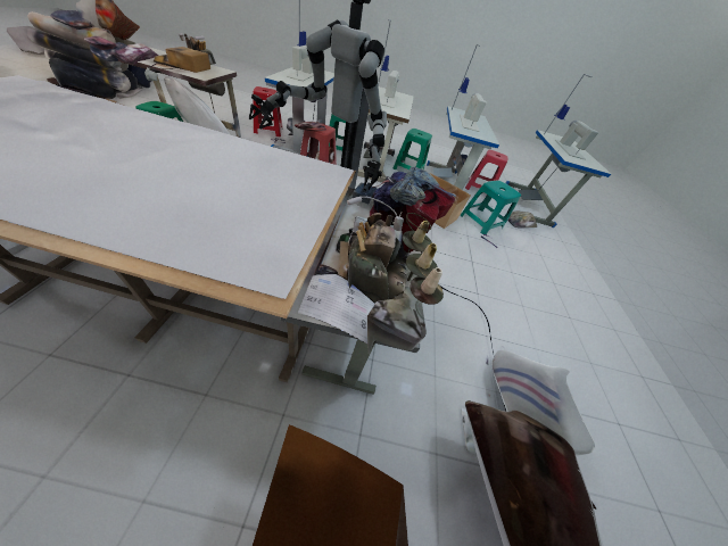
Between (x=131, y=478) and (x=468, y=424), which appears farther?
(x=468, y=424)

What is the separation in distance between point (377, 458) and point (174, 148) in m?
1.761

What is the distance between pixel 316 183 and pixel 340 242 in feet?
1.165

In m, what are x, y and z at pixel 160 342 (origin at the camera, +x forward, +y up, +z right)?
(1.339, -0.377, -1.094)

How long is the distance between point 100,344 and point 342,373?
1262 mm

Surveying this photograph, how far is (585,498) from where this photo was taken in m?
0.960

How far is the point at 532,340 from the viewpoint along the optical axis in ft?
5.984

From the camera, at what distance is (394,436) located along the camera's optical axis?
1.254m

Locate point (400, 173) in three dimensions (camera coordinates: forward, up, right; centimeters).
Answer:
(122.0, 48.9, 18.2)

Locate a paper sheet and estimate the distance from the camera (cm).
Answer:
[331,303], 88.1 cm

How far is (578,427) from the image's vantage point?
1.197 meters

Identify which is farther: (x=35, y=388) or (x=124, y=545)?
(x=35, y=388)

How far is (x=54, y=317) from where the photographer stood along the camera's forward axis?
4.335 ft

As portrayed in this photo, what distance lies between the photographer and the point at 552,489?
0.937 m

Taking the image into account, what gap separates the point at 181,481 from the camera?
1007 millimetres

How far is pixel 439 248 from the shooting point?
7.684ft

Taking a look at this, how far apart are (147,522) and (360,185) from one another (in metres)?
1.665

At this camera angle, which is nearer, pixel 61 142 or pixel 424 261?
pixel 424 261

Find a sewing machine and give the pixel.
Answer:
[377, 280]
